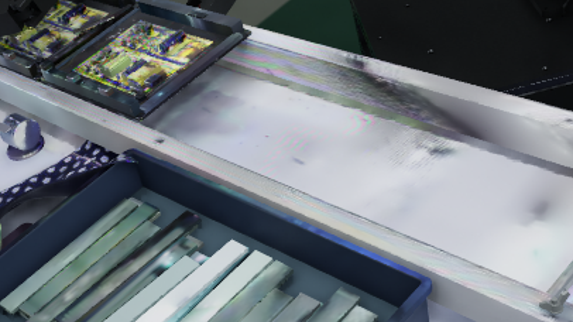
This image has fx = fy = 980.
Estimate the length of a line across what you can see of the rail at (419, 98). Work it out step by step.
True size ≈ 5.6 cm
Opposite edges: (413, 118), (427, 72)
Size in the image = √((427 - 413)² + (118 - 72)²) = 48 px
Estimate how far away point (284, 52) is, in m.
1.207
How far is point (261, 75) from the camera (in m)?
1.292
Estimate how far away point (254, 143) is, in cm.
117.5
